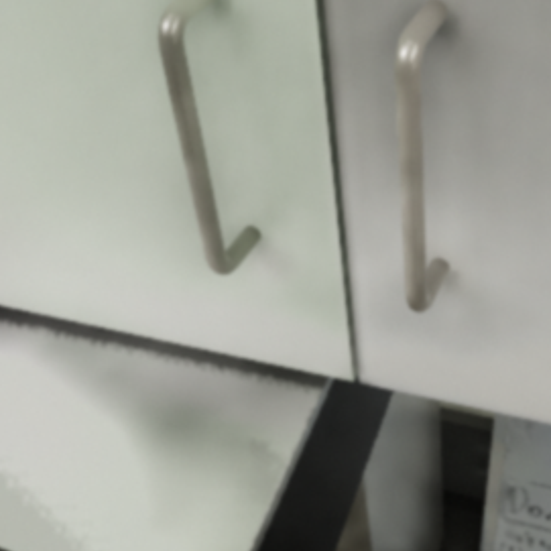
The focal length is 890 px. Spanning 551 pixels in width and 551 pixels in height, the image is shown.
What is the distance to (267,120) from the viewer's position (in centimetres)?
33.5

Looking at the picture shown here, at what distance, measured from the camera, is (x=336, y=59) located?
0.306 meters

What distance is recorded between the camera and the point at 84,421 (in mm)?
417

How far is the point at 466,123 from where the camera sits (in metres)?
0.298

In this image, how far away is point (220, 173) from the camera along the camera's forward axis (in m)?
0.361

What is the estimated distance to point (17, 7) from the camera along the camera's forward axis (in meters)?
0.355

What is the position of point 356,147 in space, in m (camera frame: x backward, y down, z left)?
(-0.324, -0.047, -0.030)

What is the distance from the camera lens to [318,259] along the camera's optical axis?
366 mm

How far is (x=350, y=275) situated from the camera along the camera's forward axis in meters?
0.363

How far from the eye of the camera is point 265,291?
1.283 feet

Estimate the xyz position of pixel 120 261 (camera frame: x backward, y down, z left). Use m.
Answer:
(-0.420, -0.006, 0.068)
